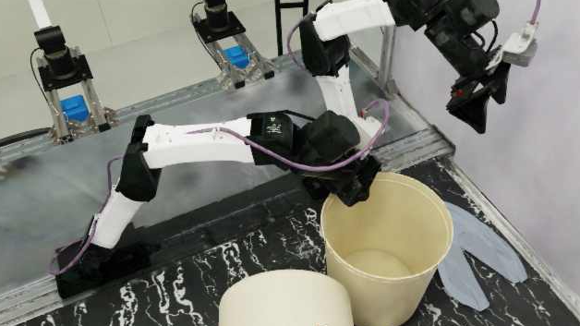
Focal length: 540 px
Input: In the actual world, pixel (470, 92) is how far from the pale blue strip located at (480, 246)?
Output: About 1.5 feet
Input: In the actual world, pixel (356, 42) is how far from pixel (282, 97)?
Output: About 1.2 feet
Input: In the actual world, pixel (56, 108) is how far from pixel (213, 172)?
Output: About 1.8 feet
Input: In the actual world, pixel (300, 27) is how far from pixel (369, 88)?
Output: About 1.9 feet
